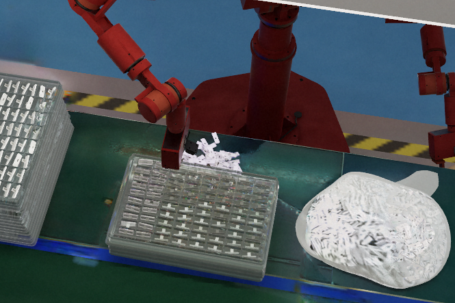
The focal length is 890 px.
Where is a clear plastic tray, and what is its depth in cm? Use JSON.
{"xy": [202, 252], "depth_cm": 212.4}
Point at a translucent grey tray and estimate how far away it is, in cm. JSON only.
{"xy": [256, 270], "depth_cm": 214.7}
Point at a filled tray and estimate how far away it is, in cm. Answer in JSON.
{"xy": [1, 150], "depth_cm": 217.5}
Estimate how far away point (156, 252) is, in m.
2.17
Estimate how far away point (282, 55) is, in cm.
272.7
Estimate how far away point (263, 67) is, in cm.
277.9
